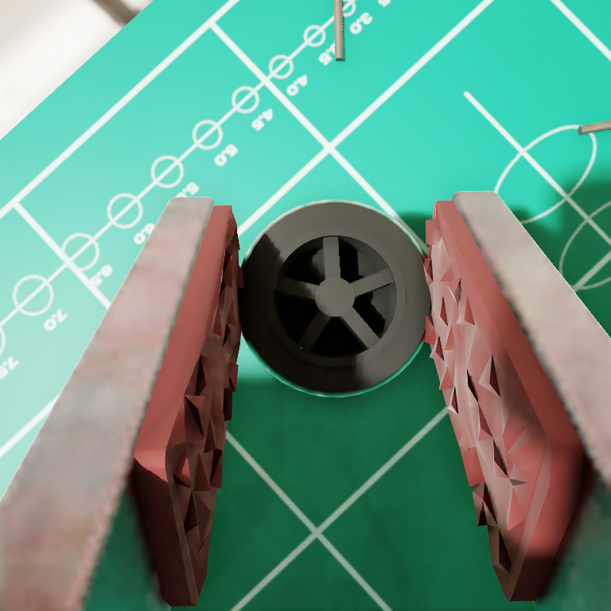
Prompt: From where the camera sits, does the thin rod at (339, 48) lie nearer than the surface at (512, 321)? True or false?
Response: False.

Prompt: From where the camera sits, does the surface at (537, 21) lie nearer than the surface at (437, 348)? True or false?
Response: False.

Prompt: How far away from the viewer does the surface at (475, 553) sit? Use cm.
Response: 10.7

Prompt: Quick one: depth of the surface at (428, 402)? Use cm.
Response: 10.8

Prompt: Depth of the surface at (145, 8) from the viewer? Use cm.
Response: 11.2

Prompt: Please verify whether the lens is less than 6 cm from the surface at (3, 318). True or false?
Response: False.

